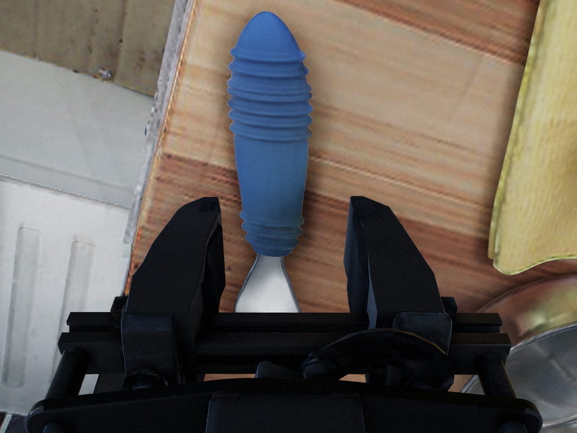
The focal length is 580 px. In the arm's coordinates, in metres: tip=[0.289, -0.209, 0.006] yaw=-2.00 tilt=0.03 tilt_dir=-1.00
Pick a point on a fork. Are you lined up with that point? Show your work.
Fork: pixel (266, 80)
Spot straight below the gripper: (284, 202)
Error right in the picture ~ -0.005 m
Error up in the picture ~ 0.042 m
Picture right, in the arm's axes = (cos(yaw), sin(yaw)) = (cos(-2.00), sin(-2.00)) = (-0.416, -0.909)
Picture up, in the arm's axes = (-sin(yaw), cos(yaw)) = (0.909, -0.416)
Move = error right * picture right + error up * picture up = -0.005 * (-0.416, -0.909) + 0.042 * (0.909, -0.416) = (0.040, -0.013) m
Goal = tip + move = (0.289, -0.209) + (0.040, -0.013) = (0.329, -0.222) m
Length of the move = sqrt(0.040**2 + (-0.013)**2) = 0.042 m
Lined up (within 0.02 m)? 0.042 >= 0.02, so no
